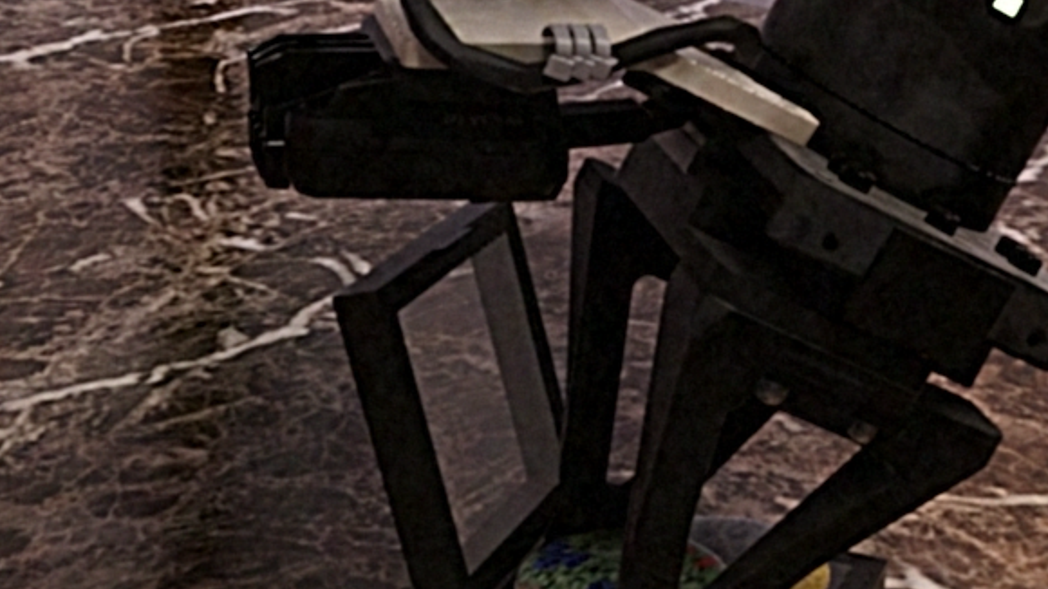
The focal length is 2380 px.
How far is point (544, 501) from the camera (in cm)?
51.1
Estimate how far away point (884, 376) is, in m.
0.424
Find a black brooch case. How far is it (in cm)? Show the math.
Pixel: (443, 510)
Endpoints: (417, 236), (511, 570)
Apparent size = √((511 − 417)² + (570 − 236)²) = 347 px
Physical size ≈ 7.1 cm
Depth = focal length × physical size ÷ apparent size = 2380 × 7.1 ÷ 347 = 48.7 cm
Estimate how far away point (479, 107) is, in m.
0.412
